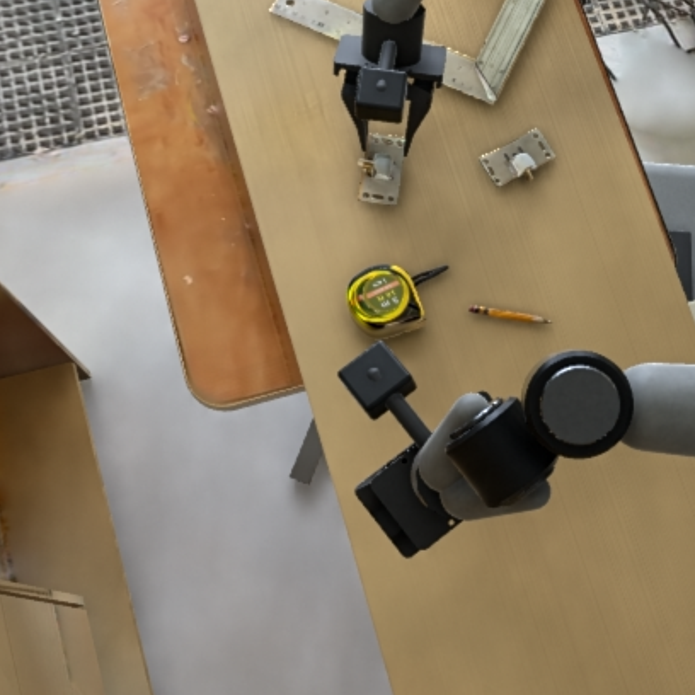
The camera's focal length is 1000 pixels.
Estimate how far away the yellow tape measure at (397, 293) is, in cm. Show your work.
Real span ≈ 6.4 cm
Opposite edges: (397, 267), (397, 335)
Apparent span = 335 − 267 = 68 px
Depth = focal length × real span / apparent span = 1000 × 6.4 / 68 = 94.1 cm
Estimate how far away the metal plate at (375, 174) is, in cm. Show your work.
Real span ≈ 4.1 cm
Opposite edges: (361, 166), (401, 172)
Apparent span = √((401 − 361)² + (172 − 166)²) = 40 px
Depth = focal length × real span / apparent span = 1000 × 4.1 / 40 = 102.5 cm
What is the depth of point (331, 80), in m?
1.039
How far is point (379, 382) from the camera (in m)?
0.712
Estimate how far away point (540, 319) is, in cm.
97.9
